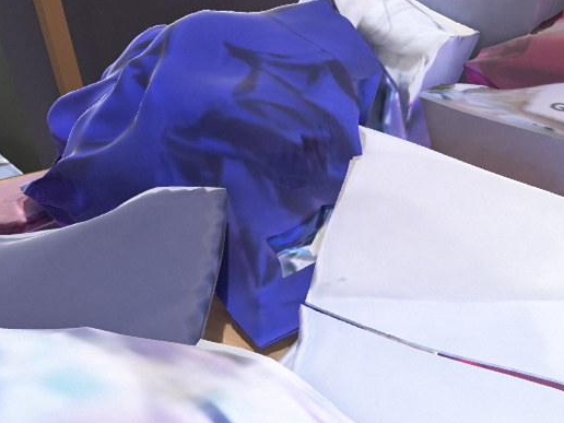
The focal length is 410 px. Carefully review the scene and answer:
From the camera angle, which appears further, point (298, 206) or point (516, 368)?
point (298, 206)

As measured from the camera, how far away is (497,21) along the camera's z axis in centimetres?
33.2

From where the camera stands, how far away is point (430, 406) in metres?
0.127

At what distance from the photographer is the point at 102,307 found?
0.562 feet

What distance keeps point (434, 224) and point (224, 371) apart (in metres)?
0.122

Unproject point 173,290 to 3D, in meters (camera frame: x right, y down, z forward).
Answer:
(-0.042, 0.032, 0.176)

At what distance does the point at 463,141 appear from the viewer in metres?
0.277

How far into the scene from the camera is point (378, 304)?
0.565 feet

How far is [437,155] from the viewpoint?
0.255 meters

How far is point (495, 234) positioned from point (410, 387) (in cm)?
9.7

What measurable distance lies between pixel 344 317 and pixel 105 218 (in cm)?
13.0

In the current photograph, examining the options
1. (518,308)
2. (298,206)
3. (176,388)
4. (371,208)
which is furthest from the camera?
(298,206)

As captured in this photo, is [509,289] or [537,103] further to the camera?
[537,103]

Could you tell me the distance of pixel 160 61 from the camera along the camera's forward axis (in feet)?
0.900

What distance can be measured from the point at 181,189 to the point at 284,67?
0.365 ft

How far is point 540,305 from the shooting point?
159 millimetres

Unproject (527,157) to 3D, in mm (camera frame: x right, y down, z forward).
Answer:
(172, -37, 256)
